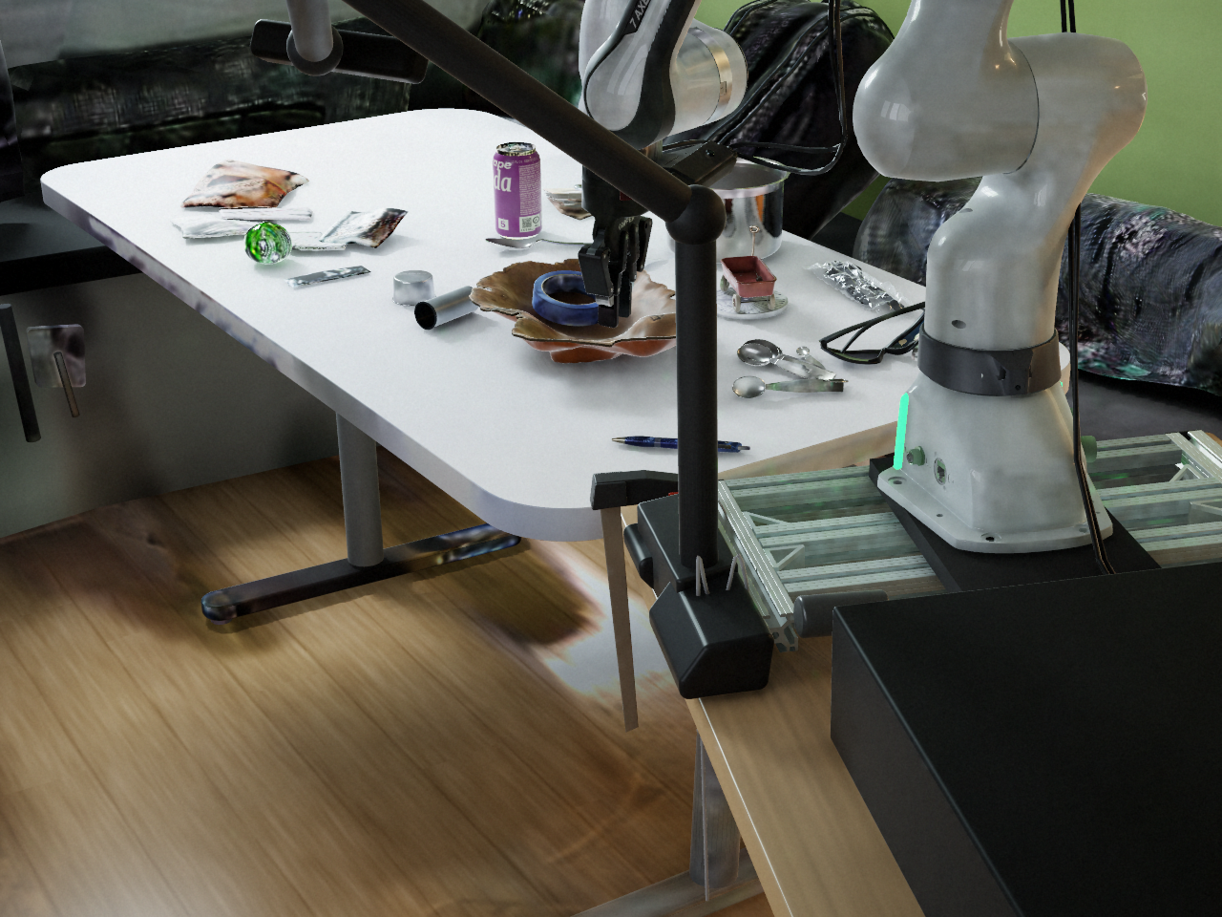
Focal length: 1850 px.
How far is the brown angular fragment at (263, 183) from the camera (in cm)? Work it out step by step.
Real size ≈ 16.2 cm
Edge pixels: (196, 183), (305, 183)
Apparent size = 305 - 196 = 109 px
Depth = focal length * real size / apparent size = 1850 * 16.2 / 109 = 275.0 cm
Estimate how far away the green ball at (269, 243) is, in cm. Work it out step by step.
Real size ≈ 6.2 cm
Edge pixels: (246, 232), (289, 254)
Apparent size = sqrt((289 - 246)^2 + (254 - 232)^2) = 48 px
Depth = focal length * real size / apparent size = 1850 * 6.2 / 48 = 239.0 cm
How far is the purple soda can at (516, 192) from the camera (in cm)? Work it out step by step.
Real size ≈ 13.1 cm
Edge pixels: (515, 142), (518, 238)
Apparent size = sqrt((518 - 515)^2 + (238 - 142)^2) = 96 px
Depth = focal length * real size / apparent size = 1850 * 13.1 / 96 = 252.4 cm
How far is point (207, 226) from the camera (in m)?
2.577
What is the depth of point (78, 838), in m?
2.536
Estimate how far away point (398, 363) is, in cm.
212.2
